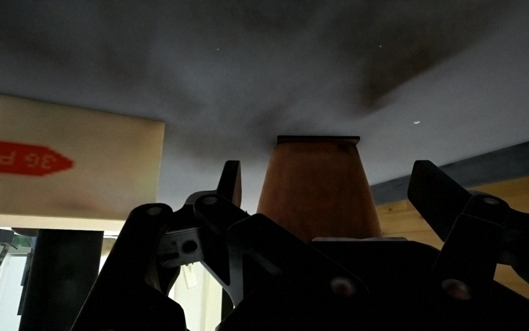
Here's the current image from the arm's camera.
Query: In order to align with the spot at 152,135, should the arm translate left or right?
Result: Left
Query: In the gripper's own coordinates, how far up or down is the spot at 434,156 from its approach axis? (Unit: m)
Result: Down by 0.022 metres
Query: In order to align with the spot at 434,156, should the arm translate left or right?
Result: Right
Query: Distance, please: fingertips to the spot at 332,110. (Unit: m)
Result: Around 0.030 metres
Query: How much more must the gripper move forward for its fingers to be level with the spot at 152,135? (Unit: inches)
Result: Around 0.5 inches
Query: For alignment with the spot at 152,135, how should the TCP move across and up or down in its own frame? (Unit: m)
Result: Left by 0.094 metres, up by 0.012 metres
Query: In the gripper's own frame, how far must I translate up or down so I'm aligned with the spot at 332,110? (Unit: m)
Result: Up by 0.028 metres
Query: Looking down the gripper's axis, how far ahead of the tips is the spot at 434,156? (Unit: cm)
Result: Around 6.6 centimetres
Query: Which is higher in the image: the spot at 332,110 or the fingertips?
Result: The spot at 332,110
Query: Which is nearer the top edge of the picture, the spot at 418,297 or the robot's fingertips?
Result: The robot's fingertips
